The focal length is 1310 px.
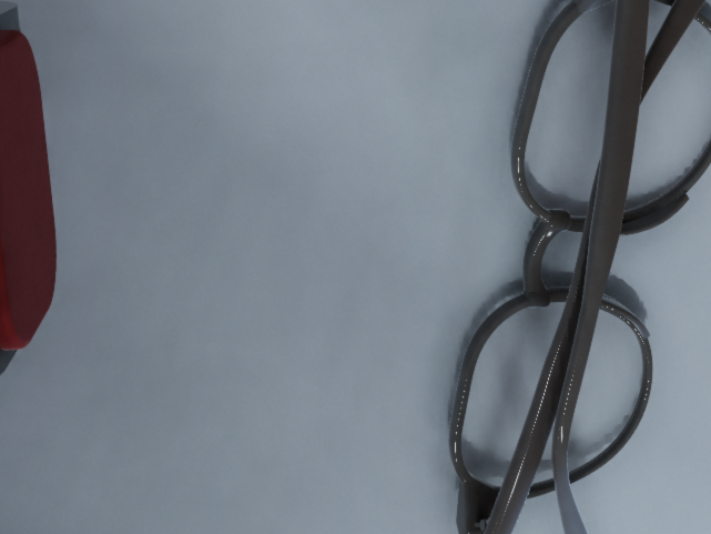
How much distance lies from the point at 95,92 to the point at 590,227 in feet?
0.342

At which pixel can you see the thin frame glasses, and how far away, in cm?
(623, 103), 25.9 cm

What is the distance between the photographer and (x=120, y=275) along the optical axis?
0.280 metres

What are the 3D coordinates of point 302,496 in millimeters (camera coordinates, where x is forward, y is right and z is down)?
(315, -13, 56)

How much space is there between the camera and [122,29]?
25.8 centimetres

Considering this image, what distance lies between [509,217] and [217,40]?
7.8 centimetres

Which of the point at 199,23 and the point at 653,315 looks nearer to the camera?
the point at 199,23

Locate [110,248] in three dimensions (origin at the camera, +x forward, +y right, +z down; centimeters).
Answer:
(27.7, -5.2, -0.4)

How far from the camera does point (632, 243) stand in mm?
308

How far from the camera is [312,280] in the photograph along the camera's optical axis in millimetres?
291

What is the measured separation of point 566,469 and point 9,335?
0.172 m

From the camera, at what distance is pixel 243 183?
27.8cm

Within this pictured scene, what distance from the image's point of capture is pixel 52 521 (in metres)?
0.302

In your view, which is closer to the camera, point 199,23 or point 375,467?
point 199,23

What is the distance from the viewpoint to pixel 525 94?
279mm

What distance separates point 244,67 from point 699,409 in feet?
0.494

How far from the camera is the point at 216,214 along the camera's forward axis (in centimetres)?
27.9

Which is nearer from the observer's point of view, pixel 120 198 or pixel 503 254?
pixel 120 198
